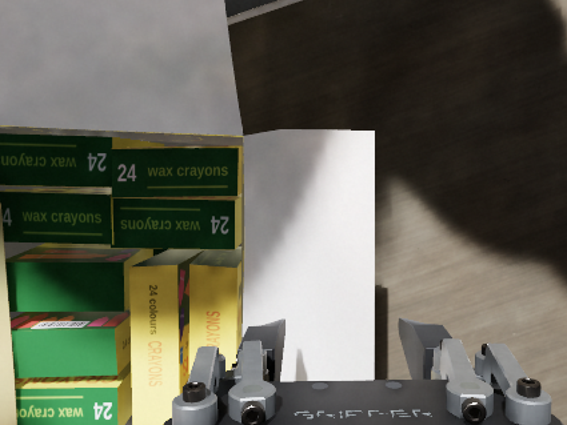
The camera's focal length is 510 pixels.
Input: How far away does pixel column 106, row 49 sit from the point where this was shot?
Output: It's about 26 centimeters away.
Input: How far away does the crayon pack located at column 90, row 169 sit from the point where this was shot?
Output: It's about 29 centimeters away.
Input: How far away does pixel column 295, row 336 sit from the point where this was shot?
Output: It's about 27 centimeters away.
